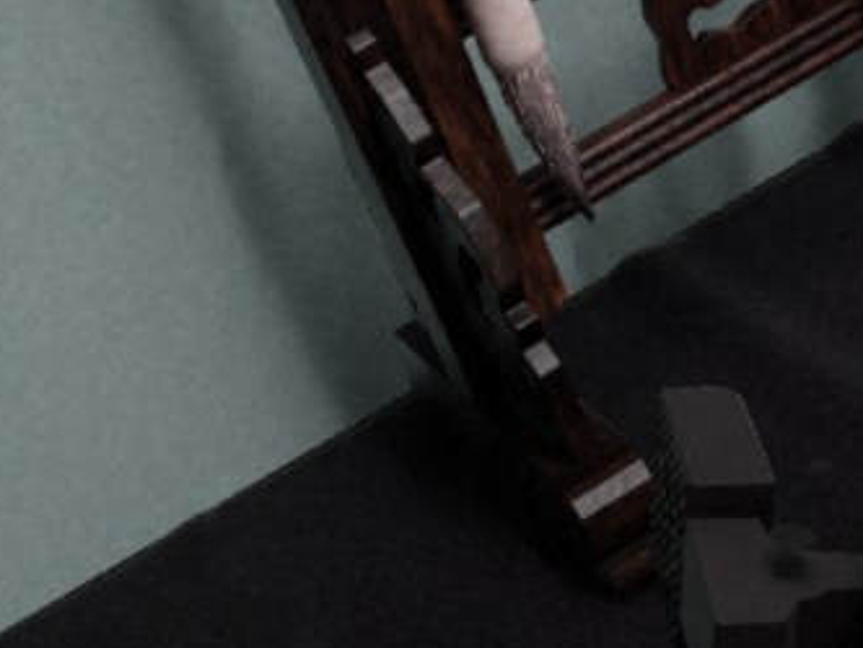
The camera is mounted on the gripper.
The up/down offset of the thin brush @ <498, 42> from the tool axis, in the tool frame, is 0.010 metres down.
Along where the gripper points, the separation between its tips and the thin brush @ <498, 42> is 0.174 metres.
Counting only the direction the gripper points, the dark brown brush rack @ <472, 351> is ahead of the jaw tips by 0.176 metres.
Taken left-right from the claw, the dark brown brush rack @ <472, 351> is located 0.025 metres to the right.
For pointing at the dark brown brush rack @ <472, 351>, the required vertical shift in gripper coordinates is down.
